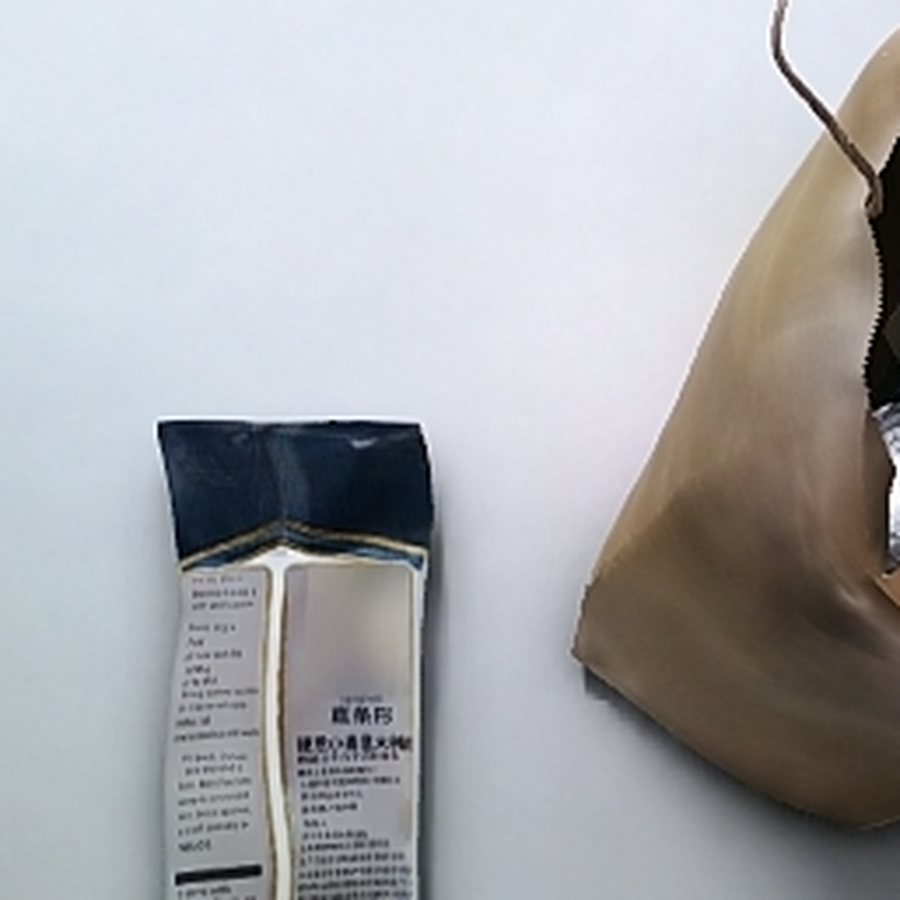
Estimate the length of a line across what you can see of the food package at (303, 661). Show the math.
Real size ≈ 8.6 cm
Edges: (175, 661), (420, 661)
Size in the image = 420 - 175 = 245 px
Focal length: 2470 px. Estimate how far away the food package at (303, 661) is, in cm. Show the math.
Depth = focal length · real size / size in the image = 2470 · 8.6 / 245 = 86.7 cm
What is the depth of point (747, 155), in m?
1.037
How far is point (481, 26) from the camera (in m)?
1.034
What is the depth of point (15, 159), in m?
0.964
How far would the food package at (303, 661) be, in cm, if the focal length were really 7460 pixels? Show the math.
Depth = focal length · real size / size in the image = 7460 · 8.6 / 245 = 261.9 cm
